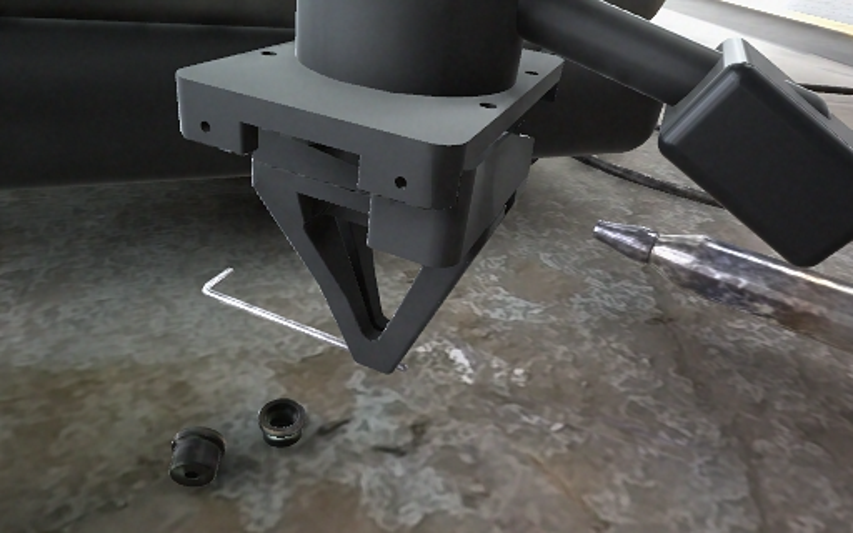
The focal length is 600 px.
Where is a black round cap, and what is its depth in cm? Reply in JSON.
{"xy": [197, 442], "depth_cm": 19.2}
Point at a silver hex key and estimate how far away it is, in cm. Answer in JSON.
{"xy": [229, 300], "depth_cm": 22.2}
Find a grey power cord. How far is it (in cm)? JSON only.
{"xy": [705, 195], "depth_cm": 45.7}
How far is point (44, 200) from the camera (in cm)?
34.2
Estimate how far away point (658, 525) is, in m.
0.205
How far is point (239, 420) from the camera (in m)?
0.222
